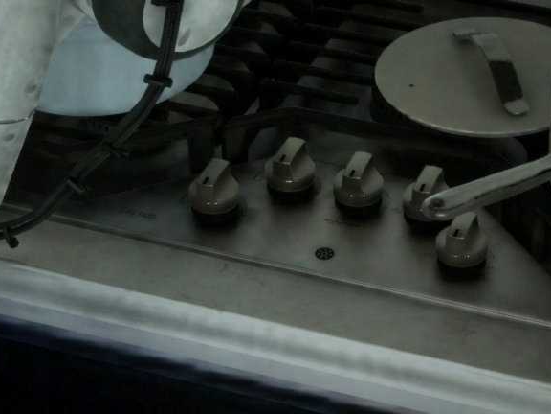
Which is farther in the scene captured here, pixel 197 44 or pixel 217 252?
pixel 217 252

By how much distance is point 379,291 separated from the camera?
2.236m

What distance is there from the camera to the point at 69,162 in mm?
2333

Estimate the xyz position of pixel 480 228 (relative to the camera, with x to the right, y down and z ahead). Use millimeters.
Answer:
(171, 18, 2289)

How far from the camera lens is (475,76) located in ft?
7.923

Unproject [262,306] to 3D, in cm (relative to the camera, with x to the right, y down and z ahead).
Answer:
(-1.0, 8.0, 222.3)

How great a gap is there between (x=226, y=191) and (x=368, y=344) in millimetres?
209

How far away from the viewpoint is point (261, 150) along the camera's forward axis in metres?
2.451

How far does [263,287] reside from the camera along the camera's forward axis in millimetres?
2244

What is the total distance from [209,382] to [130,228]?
0.146 m

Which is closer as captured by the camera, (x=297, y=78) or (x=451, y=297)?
(x=451, y=297)

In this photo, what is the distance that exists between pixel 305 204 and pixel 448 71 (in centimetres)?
19.9

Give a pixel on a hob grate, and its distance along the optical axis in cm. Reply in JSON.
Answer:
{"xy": [233, 147], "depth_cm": 237.8}

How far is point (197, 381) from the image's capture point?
228.0 cm

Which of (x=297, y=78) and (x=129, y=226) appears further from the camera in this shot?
(x=297, y=78)

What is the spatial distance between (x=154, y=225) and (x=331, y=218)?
0.148 m

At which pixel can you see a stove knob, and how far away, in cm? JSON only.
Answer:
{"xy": [212, 190], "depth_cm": 228.8}

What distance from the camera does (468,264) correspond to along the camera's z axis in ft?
7.320

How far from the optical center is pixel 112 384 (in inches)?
91.18
